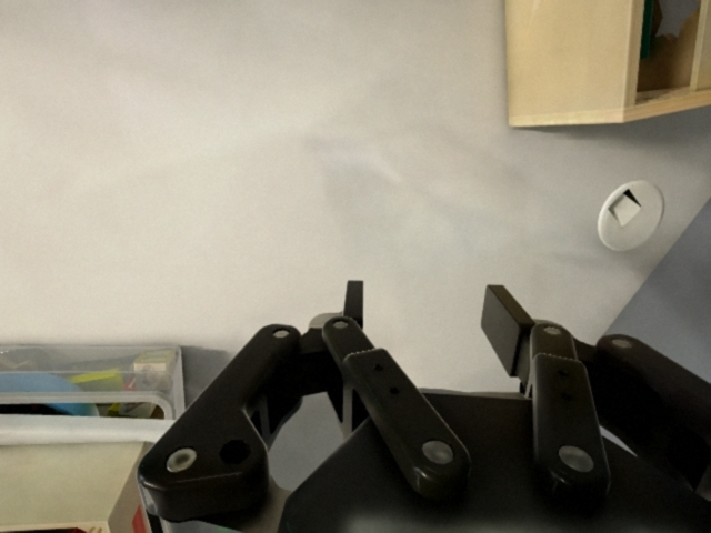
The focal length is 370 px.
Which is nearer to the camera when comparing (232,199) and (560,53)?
(560,53)

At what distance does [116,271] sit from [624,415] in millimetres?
411

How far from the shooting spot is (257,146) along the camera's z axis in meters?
0.348

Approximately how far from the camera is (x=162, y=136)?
33.4 centimetres

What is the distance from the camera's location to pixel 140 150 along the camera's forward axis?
0.335 metres

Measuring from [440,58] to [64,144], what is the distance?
347mm

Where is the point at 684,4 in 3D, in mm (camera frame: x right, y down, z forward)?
(325, -258, 365)

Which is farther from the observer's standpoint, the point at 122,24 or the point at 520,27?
the point at 520,27

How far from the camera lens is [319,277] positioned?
40.2 centimetres

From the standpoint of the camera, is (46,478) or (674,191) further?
(674,191)

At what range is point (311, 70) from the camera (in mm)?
334

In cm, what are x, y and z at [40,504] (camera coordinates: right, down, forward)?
(-20.2, 15.3, 23.7)

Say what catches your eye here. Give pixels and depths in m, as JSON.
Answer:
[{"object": "clear plastic container", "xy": [148, 380], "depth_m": 0.322}]

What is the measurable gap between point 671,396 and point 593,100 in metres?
0.246

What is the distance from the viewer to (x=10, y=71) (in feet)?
0.989

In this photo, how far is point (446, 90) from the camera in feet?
1.173

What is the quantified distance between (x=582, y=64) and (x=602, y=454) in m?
0.294

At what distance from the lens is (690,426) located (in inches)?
3.57
